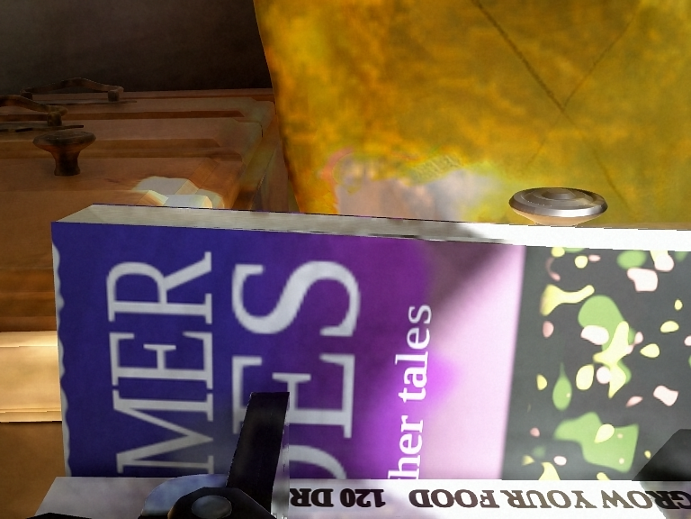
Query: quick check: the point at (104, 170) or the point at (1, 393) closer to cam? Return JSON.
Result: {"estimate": "point at (1, 393)"}
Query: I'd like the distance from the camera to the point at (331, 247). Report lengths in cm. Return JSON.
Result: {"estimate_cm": 15.1}
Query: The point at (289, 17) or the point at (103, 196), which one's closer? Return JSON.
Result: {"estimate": "point at (103, 196)"}
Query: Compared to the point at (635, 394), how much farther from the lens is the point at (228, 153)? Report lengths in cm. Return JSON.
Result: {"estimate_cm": 36.5}
